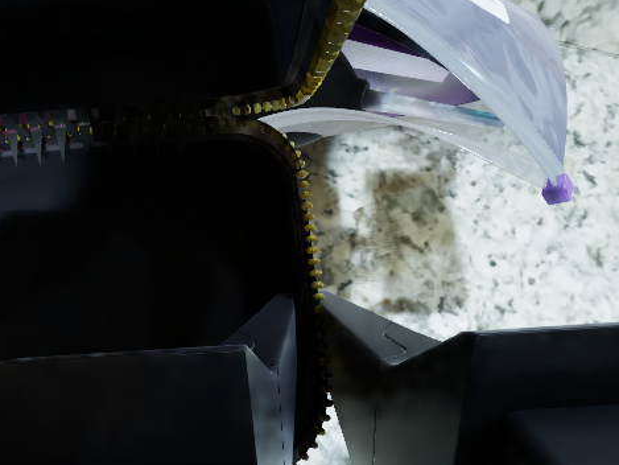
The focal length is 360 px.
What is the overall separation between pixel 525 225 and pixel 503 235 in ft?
0.044

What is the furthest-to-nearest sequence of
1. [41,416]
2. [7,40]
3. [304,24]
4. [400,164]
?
[400,164] → [7,40] → [304,24] → [41,416]

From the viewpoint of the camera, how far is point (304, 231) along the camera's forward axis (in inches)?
4.01

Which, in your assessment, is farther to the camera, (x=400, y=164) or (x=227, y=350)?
(x=400, y=164)

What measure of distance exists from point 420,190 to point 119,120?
6.03 inches

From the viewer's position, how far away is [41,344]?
10.6 cm

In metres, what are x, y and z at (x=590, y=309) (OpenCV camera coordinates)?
(0.136, 0.041, 0.191)

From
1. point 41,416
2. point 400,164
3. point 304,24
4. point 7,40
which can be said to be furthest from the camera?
point 400,164

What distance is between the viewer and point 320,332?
0.283ft

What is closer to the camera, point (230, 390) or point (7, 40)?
point (230, 390)

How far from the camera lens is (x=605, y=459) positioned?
0.101 feet

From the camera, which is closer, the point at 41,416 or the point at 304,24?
the point at 41,416

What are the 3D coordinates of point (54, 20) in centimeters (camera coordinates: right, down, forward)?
(-6.6, -5.3, 9.4)

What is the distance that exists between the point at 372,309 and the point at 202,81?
12.8 cm

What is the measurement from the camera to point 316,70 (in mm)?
57

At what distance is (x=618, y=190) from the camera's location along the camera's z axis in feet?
0.704

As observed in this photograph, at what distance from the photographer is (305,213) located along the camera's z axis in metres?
0.102

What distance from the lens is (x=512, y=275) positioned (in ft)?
0.635

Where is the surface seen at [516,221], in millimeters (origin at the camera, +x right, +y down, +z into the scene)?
(106, -3, 204)

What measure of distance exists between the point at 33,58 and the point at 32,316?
7.8 centimetres

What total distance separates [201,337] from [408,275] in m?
0.116

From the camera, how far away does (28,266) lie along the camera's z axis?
4.54 inches

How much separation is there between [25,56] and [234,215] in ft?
0.236
